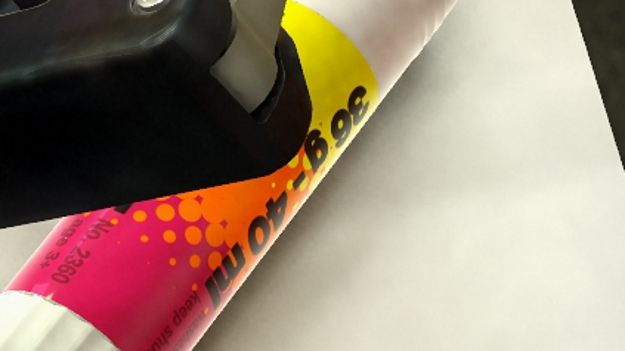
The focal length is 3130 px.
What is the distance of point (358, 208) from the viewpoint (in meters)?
0.529

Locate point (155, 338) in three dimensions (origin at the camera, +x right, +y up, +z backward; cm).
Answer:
(-2.4, -2.5, -48.5)

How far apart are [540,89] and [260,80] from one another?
0.176 meters

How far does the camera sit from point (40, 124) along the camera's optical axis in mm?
381

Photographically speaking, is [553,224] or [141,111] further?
[553,224]

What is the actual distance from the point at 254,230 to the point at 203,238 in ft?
0.036

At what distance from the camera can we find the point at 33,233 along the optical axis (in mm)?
520

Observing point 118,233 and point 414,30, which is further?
point 414,30

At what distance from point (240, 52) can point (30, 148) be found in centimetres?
3.2

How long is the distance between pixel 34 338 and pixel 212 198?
38 mm

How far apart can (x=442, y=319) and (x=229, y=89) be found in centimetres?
15.5

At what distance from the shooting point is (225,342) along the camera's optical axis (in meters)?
0.514

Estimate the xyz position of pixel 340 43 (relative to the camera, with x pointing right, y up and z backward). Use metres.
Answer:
(0.005, 0.022, -0.511)

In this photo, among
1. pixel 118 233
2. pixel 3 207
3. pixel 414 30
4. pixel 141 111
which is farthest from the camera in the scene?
pixel 414 30

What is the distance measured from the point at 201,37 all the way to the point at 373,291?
0.161 metres

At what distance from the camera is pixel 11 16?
38.2 cm

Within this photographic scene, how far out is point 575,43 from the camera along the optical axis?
1.804 feet

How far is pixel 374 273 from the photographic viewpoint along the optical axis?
52.3 centimetres

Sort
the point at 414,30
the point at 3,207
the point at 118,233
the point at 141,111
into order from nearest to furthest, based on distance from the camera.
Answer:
the point at 141,111
the point at 3,207
the point at 118,233
the point at 414,30

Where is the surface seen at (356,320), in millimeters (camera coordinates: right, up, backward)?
(7, -24, -518)

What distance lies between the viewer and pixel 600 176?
537 mm

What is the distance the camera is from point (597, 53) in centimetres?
130.1
